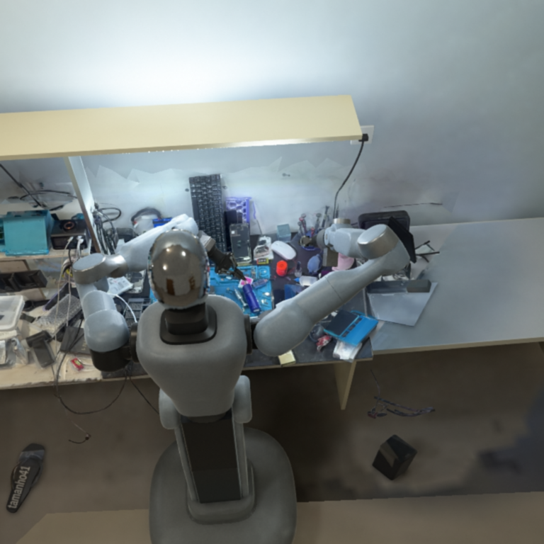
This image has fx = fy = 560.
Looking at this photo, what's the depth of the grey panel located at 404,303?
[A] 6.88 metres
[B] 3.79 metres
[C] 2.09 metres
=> C
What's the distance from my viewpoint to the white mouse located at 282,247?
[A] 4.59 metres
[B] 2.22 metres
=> B
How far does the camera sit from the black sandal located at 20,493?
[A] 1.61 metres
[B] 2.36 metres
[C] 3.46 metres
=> B
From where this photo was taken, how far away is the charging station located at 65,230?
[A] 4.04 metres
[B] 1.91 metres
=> B
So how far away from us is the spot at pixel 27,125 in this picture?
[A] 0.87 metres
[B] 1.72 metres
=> B
